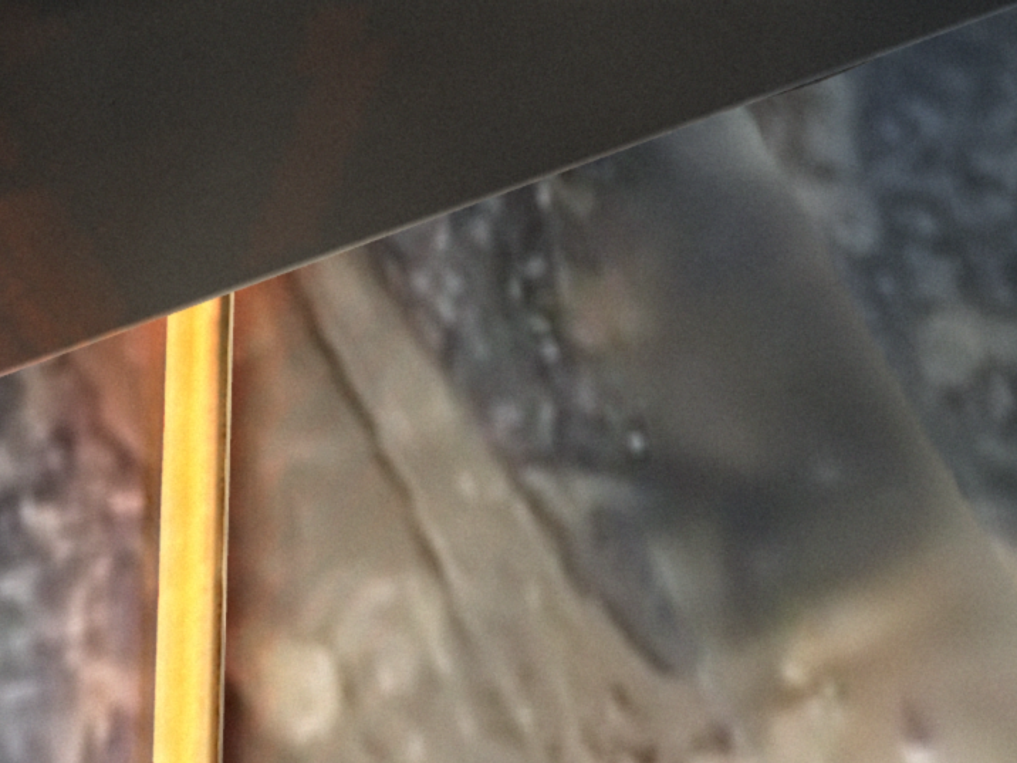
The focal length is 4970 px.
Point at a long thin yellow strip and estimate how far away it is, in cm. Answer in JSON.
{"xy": [192, 502], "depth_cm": 96.0}
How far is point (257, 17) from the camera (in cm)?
79.7
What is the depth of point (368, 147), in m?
0.85
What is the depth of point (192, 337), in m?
0.98
